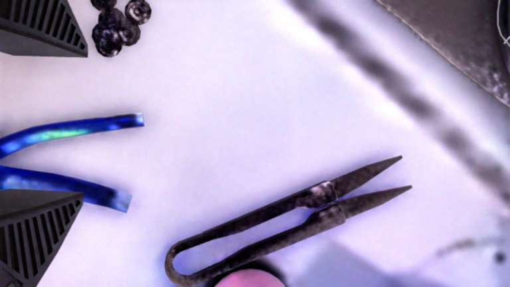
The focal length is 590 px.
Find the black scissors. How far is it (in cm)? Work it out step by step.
Location: (294, 200)
Edge pixels: (277, 200), (295, 243)
Span in pixels = √((295 − 277)² + (243 − 200)²) = 47 px
Physical span ≈ 1.9 cm
Distance = focal length × physical span ÷ span in pixels = 590 × 1.9 ÷ 47 = 23.9 cm
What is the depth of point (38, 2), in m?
0.167
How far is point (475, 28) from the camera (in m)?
0.251
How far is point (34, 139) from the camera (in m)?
0.225
